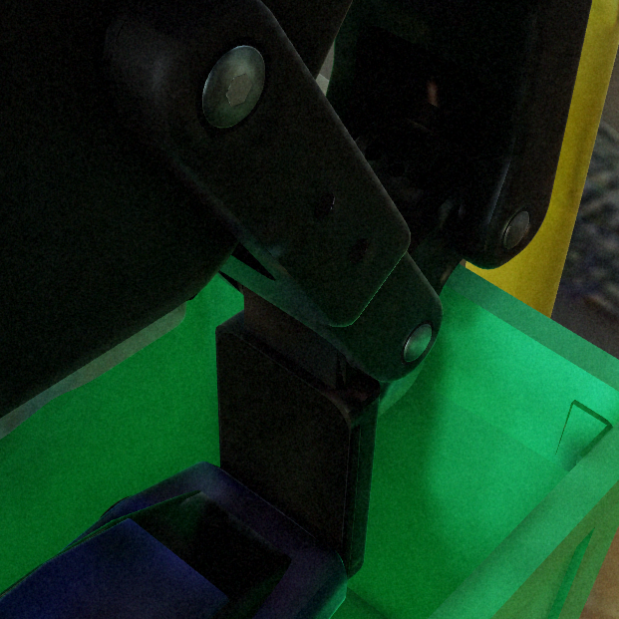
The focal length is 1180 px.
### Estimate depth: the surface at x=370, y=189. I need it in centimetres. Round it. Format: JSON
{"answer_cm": 10}

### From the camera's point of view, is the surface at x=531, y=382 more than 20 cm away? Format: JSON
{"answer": false}

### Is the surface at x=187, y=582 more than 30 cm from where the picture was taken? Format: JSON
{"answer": false}

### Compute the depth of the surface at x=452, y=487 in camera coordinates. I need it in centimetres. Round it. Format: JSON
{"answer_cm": 16}

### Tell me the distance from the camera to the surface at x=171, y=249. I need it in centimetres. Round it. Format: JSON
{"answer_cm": 9}

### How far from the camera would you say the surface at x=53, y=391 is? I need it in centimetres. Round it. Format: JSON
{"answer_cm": 9}

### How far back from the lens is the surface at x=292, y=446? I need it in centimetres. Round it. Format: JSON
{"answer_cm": 15}

